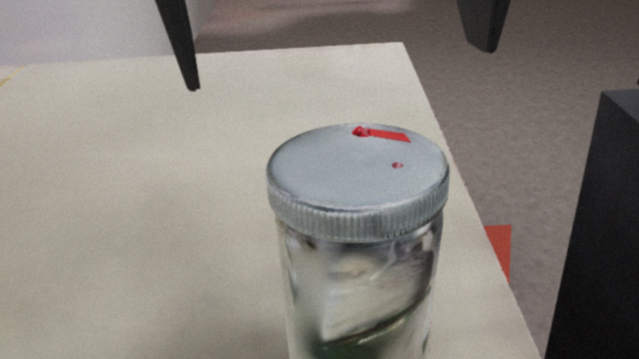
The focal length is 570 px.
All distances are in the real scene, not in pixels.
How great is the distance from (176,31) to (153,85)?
1.458 feet

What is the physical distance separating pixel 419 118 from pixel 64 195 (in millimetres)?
267

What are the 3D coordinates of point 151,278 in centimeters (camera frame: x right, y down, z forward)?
(-8.8, 5.2, 30.0)

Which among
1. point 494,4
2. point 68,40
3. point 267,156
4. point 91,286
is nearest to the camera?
point 494,4

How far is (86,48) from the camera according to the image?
184.5 centimetres

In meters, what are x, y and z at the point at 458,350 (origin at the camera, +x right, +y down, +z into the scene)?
(0.060, 0.074, 0.249)

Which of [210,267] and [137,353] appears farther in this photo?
[210,267]

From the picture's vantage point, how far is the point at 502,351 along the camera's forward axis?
0.812 ft

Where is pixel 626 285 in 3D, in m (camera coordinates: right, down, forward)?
(0.185, 0.064, 0.352)

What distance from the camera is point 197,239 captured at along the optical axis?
1.077ft

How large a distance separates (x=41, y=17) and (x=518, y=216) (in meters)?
1.45

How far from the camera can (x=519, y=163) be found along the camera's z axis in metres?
1.94

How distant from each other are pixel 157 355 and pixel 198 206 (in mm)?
122

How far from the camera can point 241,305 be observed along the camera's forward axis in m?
0.28

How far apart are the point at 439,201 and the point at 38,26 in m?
1.64

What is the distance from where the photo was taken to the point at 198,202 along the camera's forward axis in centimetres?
36.3

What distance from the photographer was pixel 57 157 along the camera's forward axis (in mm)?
428

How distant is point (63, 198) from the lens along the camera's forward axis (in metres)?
0.38

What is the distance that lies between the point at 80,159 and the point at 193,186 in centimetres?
10.5

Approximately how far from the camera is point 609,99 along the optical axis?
0.36 m

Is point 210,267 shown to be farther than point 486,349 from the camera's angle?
Yes

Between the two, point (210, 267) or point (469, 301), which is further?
point (210, 267)

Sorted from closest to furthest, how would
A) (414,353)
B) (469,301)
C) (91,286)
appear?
(414,353)
(469,301)
(91,286)
